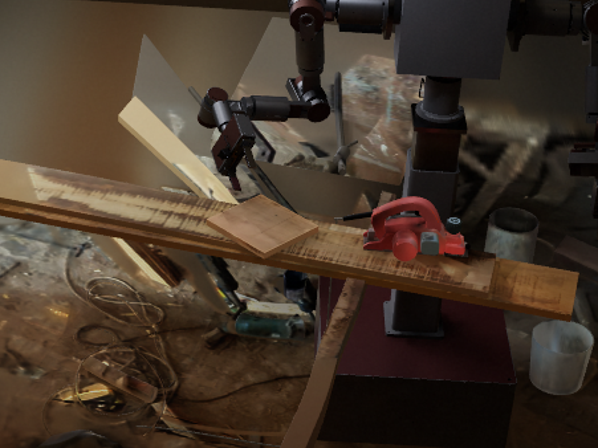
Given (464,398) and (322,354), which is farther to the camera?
(464,398)

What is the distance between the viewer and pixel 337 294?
460.8 cm

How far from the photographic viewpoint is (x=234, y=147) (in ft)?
12.857

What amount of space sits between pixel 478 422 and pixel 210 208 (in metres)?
1.076

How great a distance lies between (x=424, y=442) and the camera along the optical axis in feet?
14.380

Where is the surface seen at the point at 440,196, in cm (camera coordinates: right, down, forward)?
(40.7, -7.8, 419.2)

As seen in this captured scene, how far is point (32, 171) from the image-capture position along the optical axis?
4.048m

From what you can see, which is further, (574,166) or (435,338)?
(435,338)

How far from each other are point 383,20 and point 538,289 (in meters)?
0.831

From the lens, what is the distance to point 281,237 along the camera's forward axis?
149.50 inches

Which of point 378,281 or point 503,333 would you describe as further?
point 503,333

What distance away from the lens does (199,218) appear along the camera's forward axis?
12.771 feet

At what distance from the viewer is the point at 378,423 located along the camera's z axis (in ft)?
14.264

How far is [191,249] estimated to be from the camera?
3.817 meters

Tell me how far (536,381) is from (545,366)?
82 millimetres

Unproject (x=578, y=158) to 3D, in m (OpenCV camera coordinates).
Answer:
(0.751, -0.176, 3.925)

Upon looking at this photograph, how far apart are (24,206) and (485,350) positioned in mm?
1454
